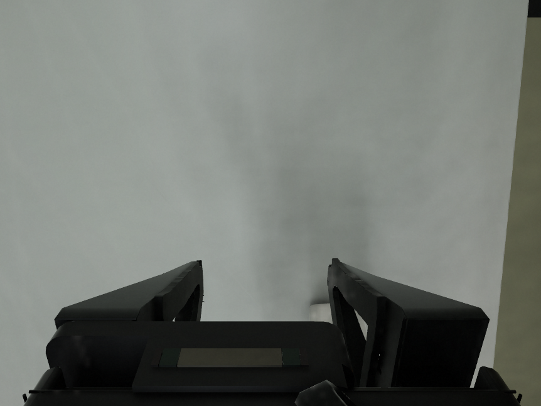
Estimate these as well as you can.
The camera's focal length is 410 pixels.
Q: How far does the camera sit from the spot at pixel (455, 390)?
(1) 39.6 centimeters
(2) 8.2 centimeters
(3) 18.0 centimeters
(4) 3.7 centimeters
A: 2
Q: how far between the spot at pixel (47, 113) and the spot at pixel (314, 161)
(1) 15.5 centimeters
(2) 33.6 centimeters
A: 1
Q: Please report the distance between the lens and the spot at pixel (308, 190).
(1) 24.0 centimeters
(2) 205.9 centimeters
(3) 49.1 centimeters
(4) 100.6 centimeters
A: 1
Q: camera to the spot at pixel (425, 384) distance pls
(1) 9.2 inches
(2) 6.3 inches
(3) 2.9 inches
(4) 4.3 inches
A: 4
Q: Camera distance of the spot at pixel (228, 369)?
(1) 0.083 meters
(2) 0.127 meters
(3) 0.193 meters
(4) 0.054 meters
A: 1
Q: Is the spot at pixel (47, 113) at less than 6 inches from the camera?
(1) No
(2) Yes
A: 1
